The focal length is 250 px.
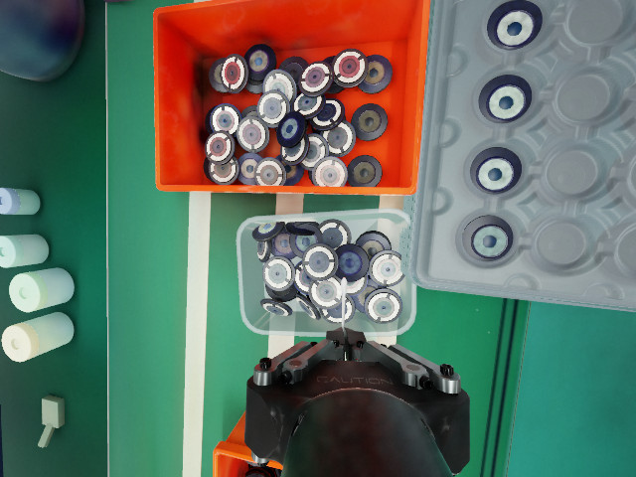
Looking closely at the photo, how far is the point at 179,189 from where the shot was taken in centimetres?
31.8

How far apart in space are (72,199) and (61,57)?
0.234 m

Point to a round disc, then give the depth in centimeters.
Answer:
[513,95], 22.2 centimeters

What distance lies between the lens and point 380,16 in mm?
300

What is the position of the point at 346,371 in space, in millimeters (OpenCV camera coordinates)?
(13, 63, 120)

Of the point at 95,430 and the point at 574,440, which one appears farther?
the point at 95,430

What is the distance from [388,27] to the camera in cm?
31.6

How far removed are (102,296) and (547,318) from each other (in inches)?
28.12

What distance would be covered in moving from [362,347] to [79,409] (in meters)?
0.663

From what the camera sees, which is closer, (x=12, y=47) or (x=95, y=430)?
(x=12, y=47)

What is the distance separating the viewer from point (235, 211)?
40.4 centimetres

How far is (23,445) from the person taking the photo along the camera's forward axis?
1.746 ft

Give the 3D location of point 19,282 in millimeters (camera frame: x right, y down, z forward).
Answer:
(-507, 75, 427)

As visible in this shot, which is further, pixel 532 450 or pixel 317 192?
pixel 532 450

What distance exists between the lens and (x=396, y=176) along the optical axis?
1.152ft

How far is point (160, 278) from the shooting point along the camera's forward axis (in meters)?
0.440

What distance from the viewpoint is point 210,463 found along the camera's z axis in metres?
0.449

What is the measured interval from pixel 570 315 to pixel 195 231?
1.817 ft

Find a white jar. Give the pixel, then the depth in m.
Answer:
(26, 340), 0.417 m
